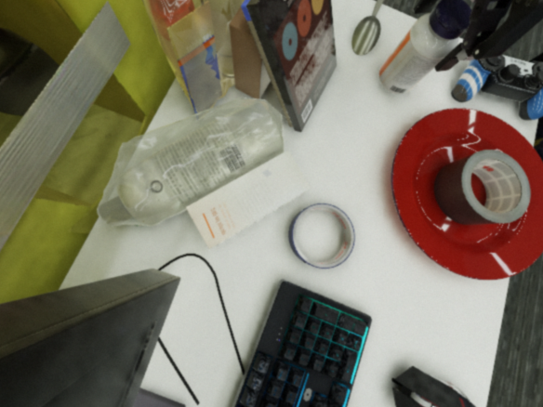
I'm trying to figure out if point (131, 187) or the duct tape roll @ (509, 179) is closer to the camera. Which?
Point (131, 187).
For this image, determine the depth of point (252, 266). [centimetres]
30 centimetres.
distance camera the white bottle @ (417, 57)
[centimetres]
30 centimetres.
